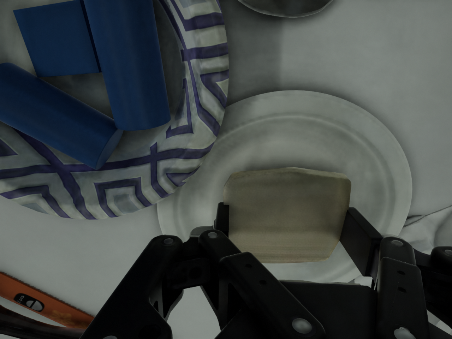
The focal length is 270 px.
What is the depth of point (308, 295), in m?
0.089
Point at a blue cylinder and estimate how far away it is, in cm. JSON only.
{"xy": [94, 139], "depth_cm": 13.2}
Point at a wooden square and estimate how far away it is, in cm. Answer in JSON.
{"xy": [315, 202], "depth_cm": 15.2}
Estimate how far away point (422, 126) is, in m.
0.158
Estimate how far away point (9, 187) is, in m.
0.139
